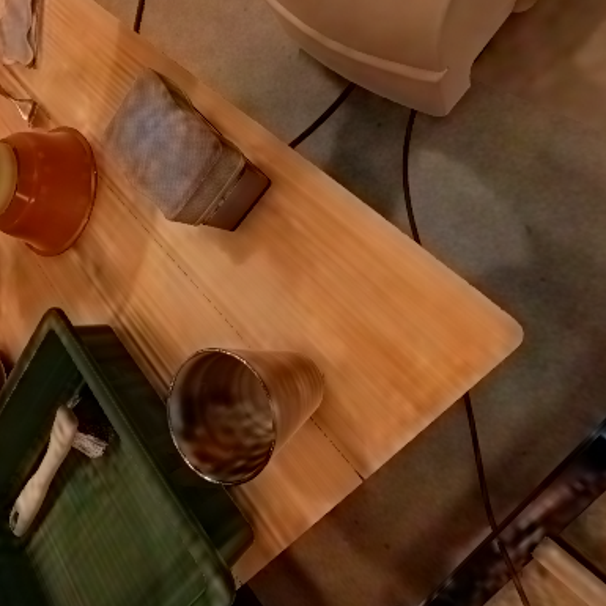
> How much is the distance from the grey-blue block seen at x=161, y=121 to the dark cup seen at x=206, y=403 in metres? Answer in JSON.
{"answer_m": 0.207}
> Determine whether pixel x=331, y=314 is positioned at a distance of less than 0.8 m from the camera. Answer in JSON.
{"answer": true}
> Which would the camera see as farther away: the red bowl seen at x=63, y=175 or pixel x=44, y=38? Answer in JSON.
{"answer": "pixel x=44, y=38"}
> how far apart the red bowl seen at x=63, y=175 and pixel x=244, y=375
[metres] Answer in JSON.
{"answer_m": 0.300}
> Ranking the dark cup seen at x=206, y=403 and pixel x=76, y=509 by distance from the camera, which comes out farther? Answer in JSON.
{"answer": "pixel x=76, y=509"}
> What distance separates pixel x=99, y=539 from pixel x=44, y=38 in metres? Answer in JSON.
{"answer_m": 0.605}
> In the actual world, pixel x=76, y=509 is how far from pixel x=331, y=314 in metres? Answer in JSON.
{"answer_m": 0.365}
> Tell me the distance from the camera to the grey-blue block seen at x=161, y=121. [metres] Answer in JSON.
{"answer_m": 0.277}
